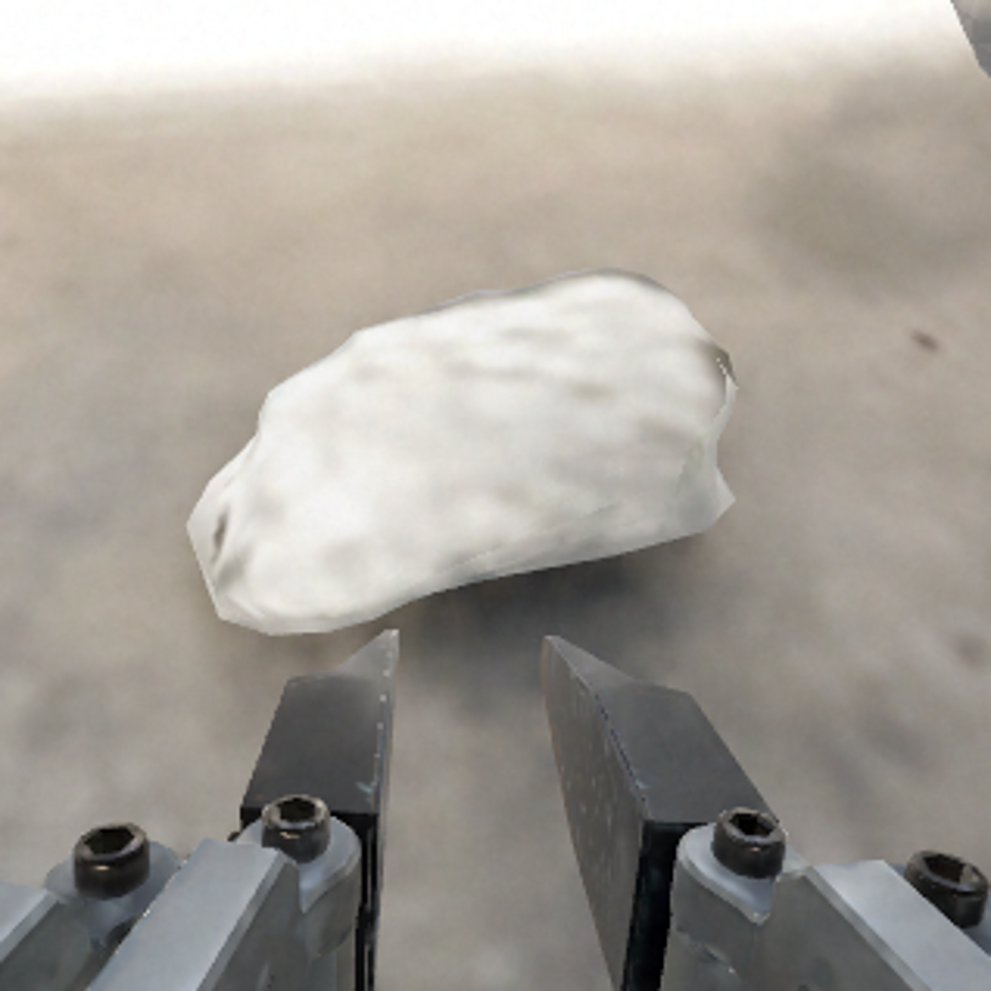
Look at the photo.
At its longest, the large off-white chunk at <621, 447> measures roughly 6.2 inches.
